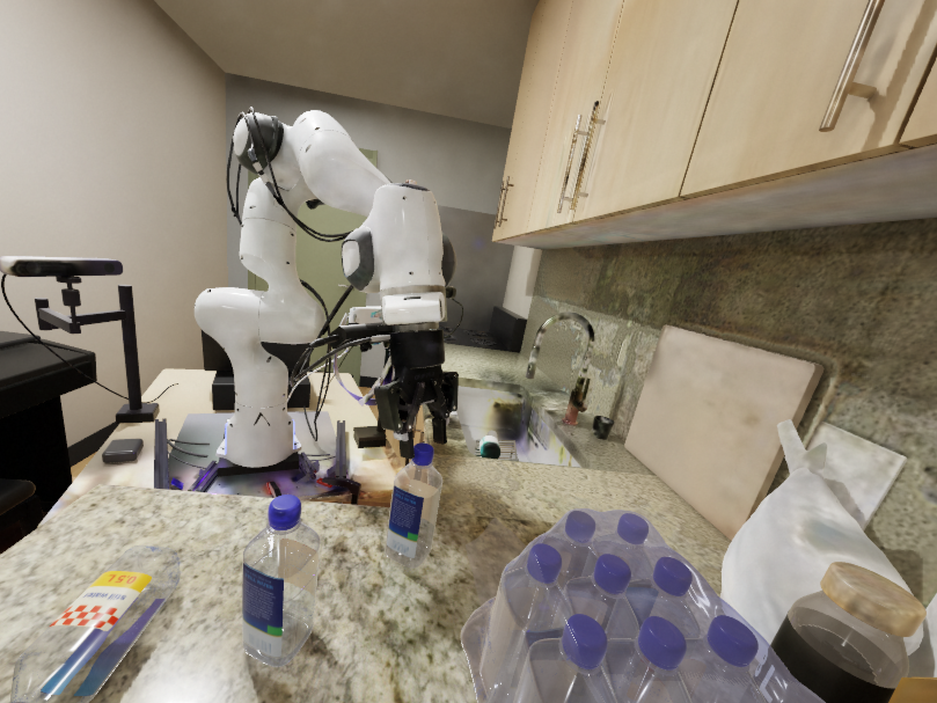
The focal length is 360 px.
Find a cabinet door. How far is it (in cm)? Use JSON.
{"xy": [627, 137], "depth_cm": 76.2}
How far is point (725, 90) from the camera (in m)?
0.519
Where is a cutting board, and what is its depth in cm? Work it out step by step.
Location: (745, 395)
Endpoints: (691, 507), (744, 345)
Apparent size = √((744 − 691)² + (507 − 345)²) = 170 px
True size ≈ 36.3 cm
Distance from the camera = focal length × true size ÷ apparent size = 360 × 36.3 ÷ 170 = 76.9 cm
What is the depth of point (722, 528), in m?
0.727
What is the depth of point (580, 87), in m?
1.033
